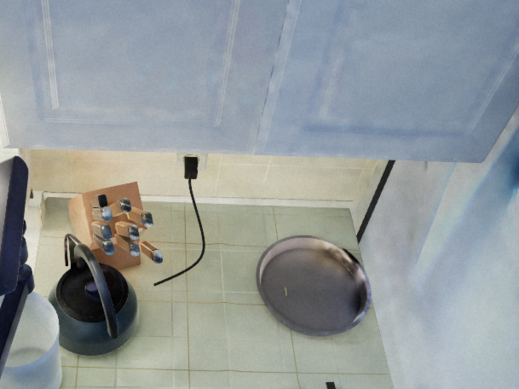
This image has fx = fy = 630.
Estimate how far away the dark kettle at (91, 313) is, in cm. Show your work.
Real size ≈ 17.6 cm
Edge pixels: (80, 354), (105, 264)
Apparent size = √((105 - 80)² + (354 - 264)²) = 93 px
Distance from the camera = focal length · real size / apparent size = 630 · 17.6 / 93 = 119.2 cm
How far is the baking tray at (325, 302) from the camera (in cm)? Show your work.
Real size ≈ 24.9 cm
Edge pixels: (256, 286), (370, 286)
Apparent size = 370 - 256 = 114 px
Distance from the camera = focal length · real size / apparent size = 630 · 24.9 / 114 = 137.6 cm
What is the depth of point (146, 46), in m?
0.797
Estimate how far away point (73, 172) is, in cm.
142.6
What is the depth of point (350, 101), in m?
0.883
